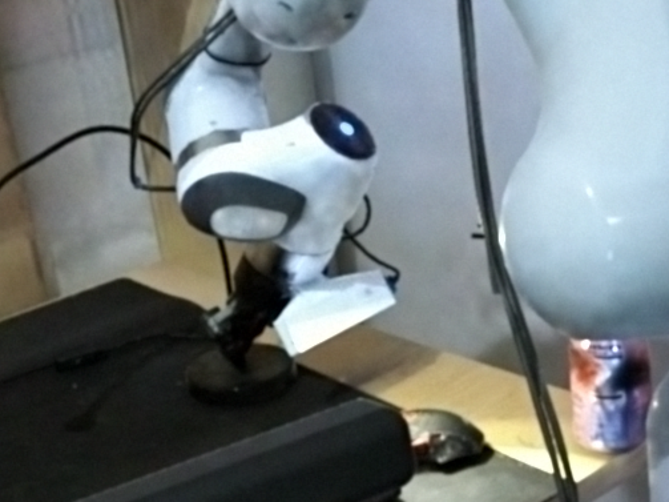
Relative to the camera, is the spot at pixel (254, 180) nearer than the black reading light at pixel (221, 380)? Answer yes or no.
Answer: Yes
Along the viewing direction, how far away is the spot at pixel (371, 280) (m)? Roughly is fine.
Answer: 1.2m
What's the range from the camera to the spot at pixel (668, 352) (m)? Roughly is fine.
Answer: 1.6m
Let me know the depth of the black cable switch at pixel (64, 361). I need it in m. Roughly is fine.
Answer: 1.4m
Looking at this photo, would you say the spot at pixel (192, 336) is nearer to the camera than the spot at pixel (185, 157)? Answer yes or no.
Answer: No
